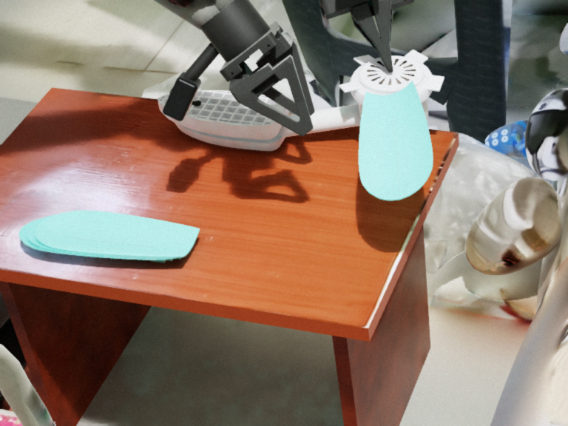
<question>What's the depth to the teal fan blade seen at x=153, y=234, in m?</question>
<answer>About 1.28 meters.</answer>
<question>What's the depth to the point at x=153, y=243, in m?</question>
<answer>About 1.27 meters.</answer>
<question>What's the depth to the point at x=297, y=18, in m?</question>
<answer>About 1.89 meters.</answer>
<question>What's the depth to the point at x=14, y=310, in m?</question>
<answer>About 1.37 meters.</answer>
